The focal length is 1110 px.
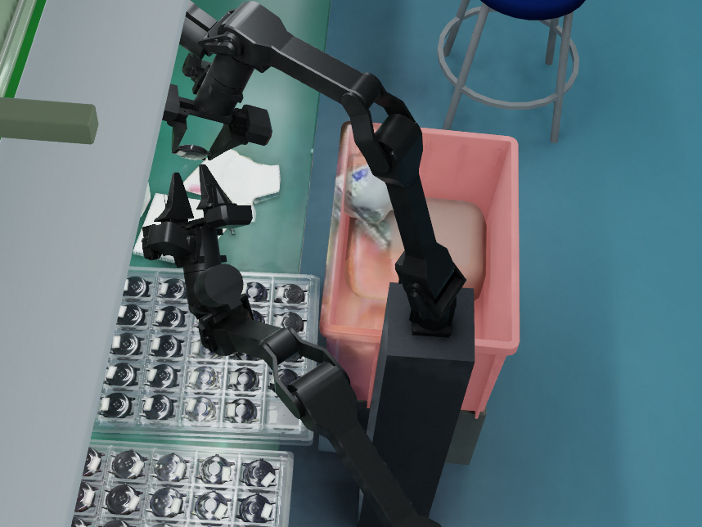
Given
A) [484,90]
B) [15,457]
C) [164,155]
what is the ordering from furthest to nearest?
[484,90]
[164,155]
[15,457]

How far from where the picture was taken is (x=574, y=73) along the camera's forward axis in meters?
2.956

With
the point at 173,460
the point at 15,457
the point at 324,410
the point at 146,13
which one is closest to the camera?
the point at 15,457

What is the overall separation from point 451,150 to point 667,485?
894 millimetres

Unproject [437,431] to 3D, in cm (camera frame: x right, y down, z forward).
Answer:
(15.3, 29.8, 195.3)

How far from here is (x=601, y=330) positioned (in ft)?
8.818

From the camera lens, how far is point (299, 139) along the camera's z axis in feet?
6.530

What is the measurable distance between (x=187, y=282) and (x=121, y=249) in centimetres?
80.0

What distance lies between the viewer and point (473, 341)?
1.769 m

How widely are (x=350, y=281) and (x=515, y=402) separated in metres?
0.523

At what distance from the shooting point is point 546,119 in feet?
10.102

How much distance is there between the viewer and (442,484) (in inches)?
95.71

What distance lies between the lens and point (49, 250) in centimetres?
83.4

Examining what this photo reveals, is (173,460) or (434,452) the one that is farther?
(434,452)

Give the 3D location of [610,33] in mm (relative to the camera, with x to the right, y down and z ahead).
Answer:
(771, -683, 3293)

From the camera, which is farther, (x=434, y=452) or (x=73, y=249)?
(x=434, y=452)

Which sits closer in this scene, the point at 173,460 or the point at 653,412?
the point at 173,460

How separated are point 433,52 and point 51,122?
242.6 cm

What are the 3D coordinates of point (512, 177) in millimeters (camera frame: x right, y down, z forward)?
(328, -175, 2249)

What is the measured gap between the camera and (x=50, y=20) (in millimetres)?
974

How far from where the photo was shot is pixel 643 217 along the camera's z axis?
2898 millimetres

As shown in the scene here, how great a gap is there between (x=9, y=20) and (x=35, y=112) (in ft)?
4.419

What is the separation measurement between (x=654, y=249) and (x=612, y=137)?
0.383m
